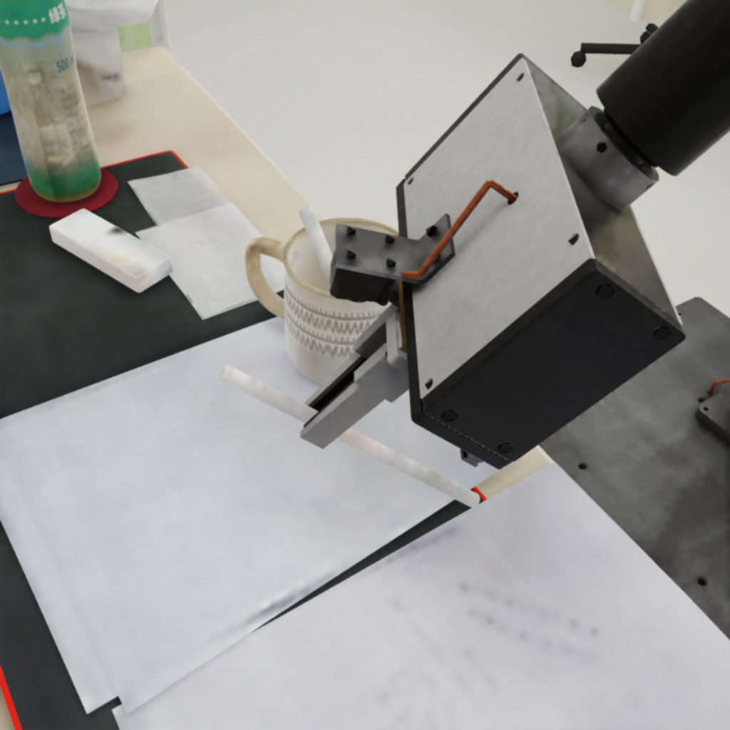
Distance of the drink bottle at [29, 81] relative to the rounded rod at [307, 215], in cm?
26.0
Distance of the spot at [461, 372] relative to the small tissue at [194, 185], in cm?
53.0
Distance of the paper sheet at [98, 693] relative to the small white box at [87, 227], in cm?
38.4
